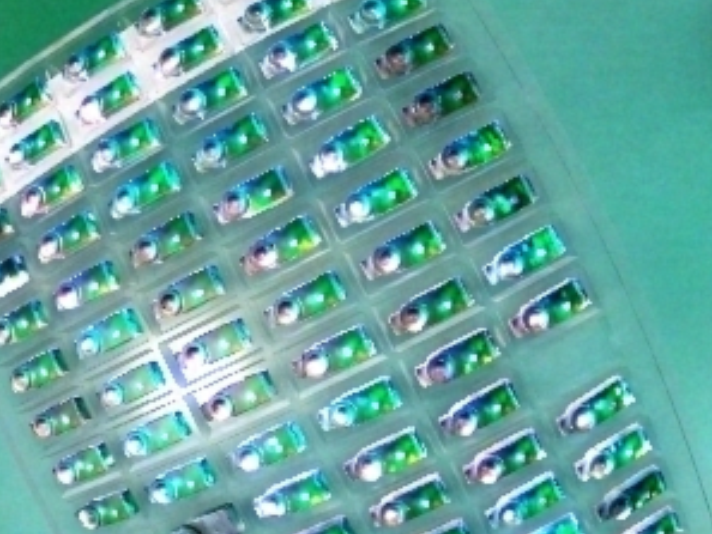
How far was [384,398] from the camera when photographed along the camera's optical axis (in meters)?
0.221

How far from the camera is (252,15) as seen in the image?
0.224 meters

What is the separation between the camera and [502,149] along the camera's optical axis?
21.9 cm

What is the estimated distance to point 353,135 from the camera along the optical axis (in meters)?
0.222

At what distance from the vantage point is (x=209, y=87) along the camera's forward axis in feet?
0.740

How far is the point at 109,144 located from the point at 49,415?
12.6 cm

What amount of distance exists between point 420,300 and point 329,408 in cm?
5.6

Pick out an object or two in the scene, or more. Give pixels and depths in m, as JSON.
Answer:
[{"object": "clear component tray", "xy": [252, 243], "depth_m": 0.231}, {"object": "dark grey electronic component", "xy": [224, 525], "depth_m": 0.222}]

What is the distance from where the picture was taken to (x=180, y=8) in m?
0.226

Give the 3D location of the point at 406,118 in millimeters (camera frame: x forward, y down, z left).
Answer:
(223, -60, -20)

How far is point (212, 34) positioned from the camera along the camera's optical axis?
0.226m

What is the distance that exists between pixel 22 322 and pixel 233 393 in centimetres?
10.5

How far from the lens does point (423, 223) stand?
221mm

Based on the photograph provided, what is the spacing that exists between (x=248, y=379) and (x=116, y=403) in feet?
0.199

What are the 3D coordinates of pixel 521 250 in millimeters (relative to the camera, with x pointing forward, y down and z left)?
(219, -6, -65)
